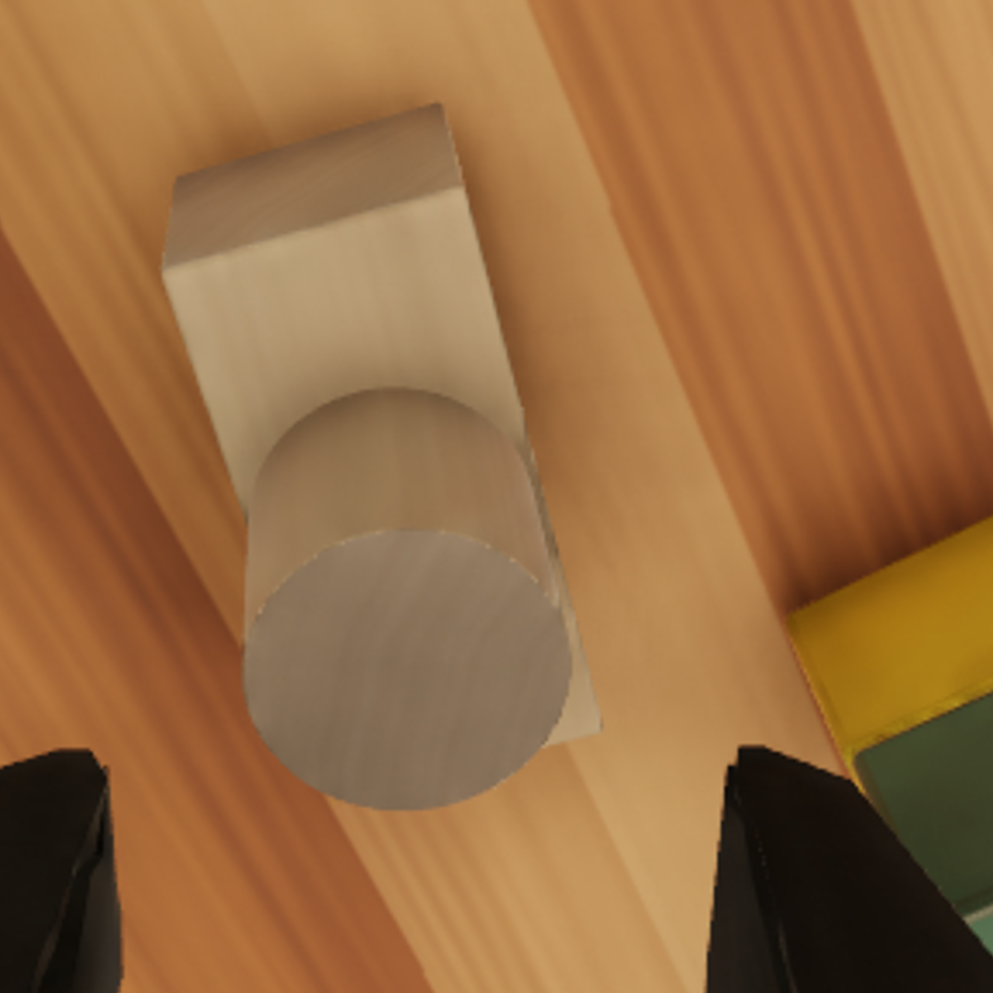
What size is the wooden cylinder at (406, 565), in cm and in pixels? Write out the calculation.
Real size: about 3.9 cm
Opposite edges: (406, 390), (406, 810)
Size in the image = 810 - 390 = 420 px
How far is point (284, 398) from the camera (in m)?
0.190
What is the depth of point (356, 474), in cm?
17.3
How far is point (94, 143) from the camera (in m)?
0.206
